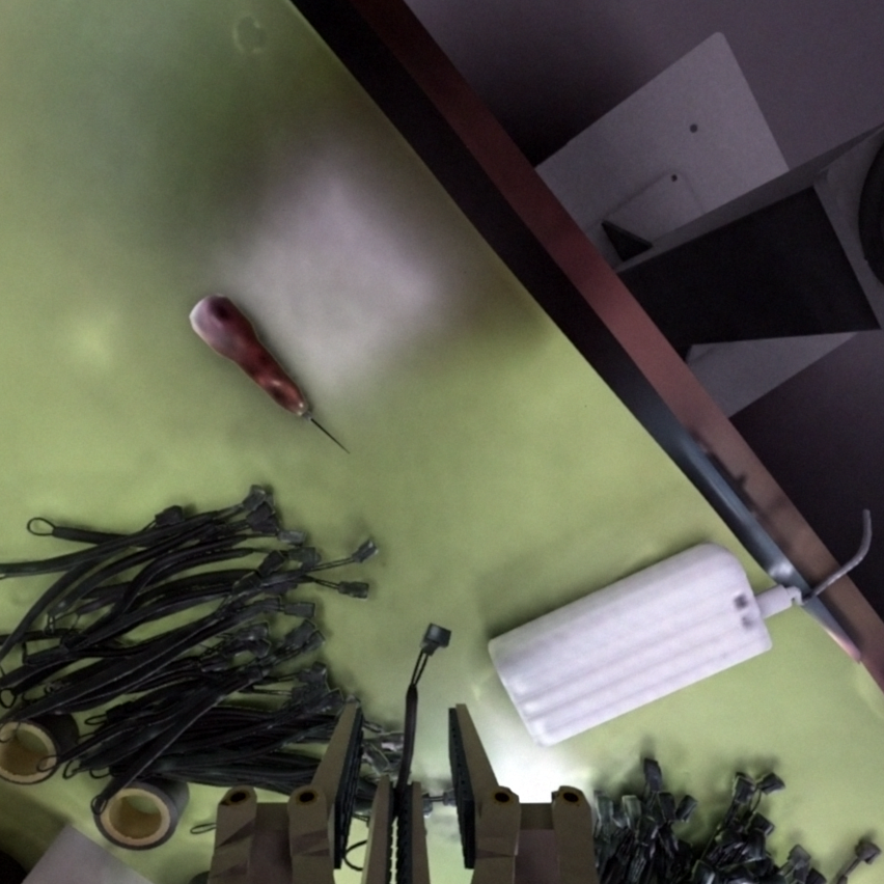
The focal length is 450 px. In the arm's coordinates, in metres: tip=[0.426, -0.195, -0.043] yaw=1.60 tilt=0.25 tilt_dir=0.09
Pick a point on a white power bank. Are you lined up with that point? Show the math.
White power bank: at (580, 664)
Spot straight below the gripper: (405, 711)
Gap right in the picture: about 0.101 m
Gap up in the picture: about -0.024 m (measured parallel to the ground, though from here the point appears above the landing spot)
Picture right, in the arm's axes = (cos(yaw), sin(yaw)) = (cos(1.60), sin(1.60)) = (-0.029, 1.000)
Picture up, in the arm's axes = (-sin(yaw), cos(yaw)) = (-1.000, -0.029)
Move = gap right * picture right + gap up * picture up = 0.101 * (-0.029, 1.000) + (-0.024) * (-1.000, -0.029) = (0.021, 0.102) m
Goal = tip + move = (0.426, -0.195) + (0.021, 0.102) = (0.447, -0.093) m
Distance to move = sqrt(0.021^2 + 0.102^2) = 0.104 m
Lined up (within 0.02 m)? 0.104 >= 0.02, so no
